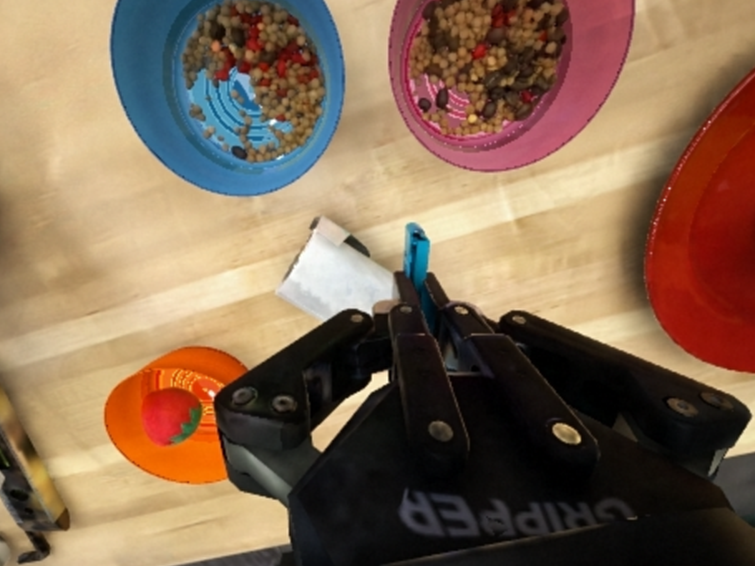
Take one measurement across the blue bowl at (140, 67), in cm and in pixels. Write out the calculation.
Real size ≈ 12.0 cm
Edge pixels: (111, 62), (343, 62)
Size in pixels = 343 - 111 = 232 px
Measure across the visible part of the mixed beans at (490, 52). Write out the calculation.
Real size ≈ 2.5 cm
Edge pixels: (474, 34), (502, 66)
Size in pixels = sqrt((502 - 474)^2 + (66 - 34)^2) = 43 px
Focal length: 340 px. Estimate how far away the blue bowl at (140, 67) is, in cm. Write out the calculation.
Distance from the camera = focal length * real size / size in pixels = 340 * 12.0 / 232 = 17.6 cm
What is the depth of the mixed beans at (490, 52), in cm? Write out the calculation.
Distance from the camera = focal length * real size / size in pixels = 340 * 2.5 / 43 = 19.8 cm
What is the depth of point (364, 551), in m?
0.054
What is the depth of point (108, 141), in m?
0.230
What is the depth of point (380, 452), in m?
0.071
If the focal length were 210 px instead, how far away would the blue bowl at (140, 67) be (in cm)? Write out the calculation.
Distance from the camera = focal length * real size / size in pixels = 210 * 12.0 / 232 = 10.9 cm
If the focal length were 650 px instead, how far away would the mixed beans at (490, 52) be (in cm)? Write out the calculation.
Distance from the camera = focal length * real size / size in pixels = 650 * 2.5 / 43 = 37.8 cm
